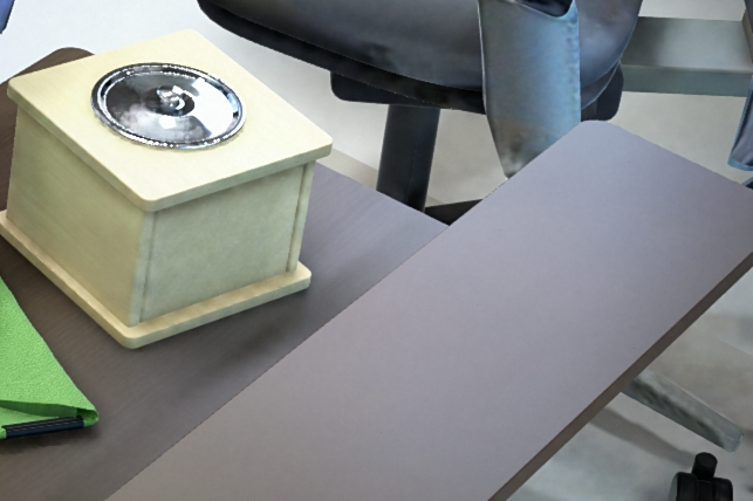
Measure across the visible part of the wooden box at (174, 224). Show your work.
Real size ≈ 18.8 cm
Edges: (125, 46), (202, 324)
Size in pixels = √((202 - 125)² + (324 - 46)²) = 288 px
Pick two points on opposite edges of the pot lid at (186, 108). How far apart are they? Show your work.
Real size ≈ 9.7 cm
Edges: (91, 92), (245, 118)
Size in pixels = √((245 - 91)² + (118 - 92)²) = 156 px
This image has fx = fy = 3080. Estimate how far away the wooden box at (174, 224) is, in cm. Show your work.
Distance from the camera = focal length × real size / size in pixels = 3080 × 18.8 / 288 = 201.1 cm
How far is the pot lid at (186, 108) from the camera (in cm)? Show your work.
Distance from the camera = focal length × real size / size in pixels = 3080 × 9.7 / 156 = 191.5 cm
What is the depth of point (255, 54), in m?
3.61
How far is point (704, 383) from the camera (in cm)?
316.8
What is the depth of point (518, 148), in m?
2.56
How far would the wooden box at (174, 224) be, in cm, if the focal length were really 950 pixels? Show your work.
Distance from the camera = focal length × real size / size in pixels = 950 × 18.8 / 288 = 62.0 cm
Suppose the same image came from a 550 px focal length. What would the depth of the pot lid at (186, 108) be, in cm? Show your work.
Distance from the camera = focal length × real size / size in pixels = 550 × 9.7 / 156 = 34.2 cm
